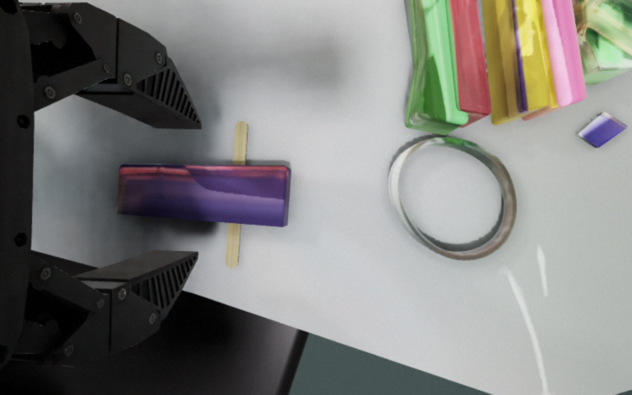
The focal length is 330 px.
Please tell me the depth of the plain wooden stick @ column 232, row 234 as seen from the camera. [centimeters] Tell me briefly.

Approximately 24.4cm.

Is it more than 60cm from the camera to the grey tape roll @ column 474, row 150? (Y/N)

N.

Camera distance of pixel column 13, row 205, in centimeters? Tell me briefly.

About 6.6cm.

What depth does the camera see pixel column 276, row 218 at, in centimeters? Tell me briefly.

22.2cm or so.

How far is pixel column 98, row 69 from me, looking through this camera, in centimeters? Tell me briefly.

It's 10.8cm away.

